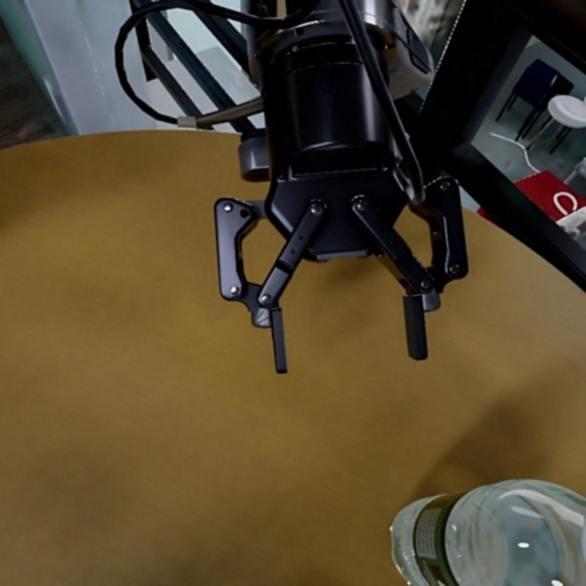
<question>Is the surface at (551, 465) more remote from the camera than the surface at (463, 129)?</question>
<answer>No.</answer>
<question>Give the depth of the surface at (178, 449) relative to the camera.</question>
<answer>Depth: 14.6 inches.</answer>
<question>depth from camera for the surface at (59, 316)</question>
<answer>Roughly 16.3 inches from the viewpoint.</answer>
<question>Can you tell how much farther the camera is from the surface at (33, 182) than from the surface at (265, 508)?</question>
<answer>Roughly 4.8 inches farther from the camera.</answer>
